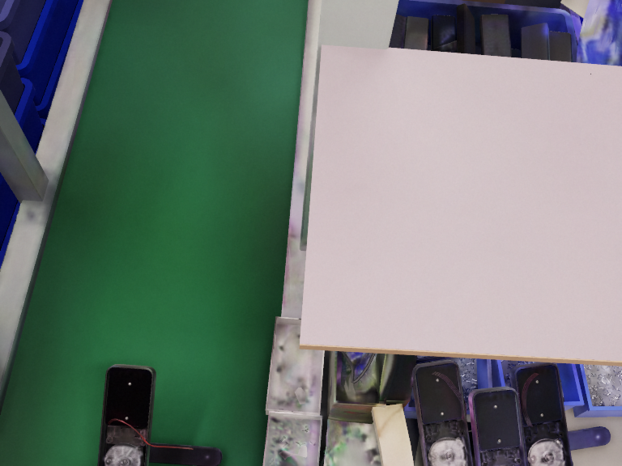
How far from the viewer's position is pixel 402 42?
1736 millimetres

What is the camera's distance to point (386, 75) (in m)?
0.676

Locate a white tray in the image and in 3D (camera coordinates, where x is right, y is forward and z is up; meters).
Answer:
(304, 390), at (-0.009, 0.986, -0.222)

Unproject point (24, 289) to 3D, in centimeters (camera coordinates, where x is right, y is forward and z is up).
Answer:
(-42.4, 103.5, -8.3)

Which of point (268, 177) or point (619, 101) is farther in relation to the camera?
point (268, 177)

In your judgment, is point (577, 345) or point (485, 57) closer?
point (577, 345)

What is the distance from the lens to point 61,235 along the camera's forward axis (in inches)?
43.51

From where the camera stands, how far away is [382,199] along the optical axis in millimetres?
610

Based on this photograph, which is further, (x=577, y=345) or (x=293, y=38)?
(x=293, y=38)

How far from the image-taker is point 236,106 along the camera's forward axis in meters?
1.242

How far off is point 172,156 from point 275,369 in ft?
1.371

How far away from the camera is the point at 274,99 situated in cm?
125.3

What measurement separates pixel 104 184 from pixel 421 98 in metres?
0.664

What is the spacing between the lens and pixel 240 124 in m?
1.224

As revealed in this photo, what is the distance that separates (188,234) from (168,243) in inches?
1.35

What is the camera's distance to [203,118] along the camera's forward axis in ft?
4.021

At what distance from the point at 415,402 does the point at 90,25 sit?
2.954 ft

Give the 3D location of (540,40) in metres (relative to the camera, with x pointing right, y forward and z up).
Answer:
(0.557, 1.695, 0.467)

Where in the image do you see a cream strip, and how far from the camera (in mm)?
[390,433], 901 mm
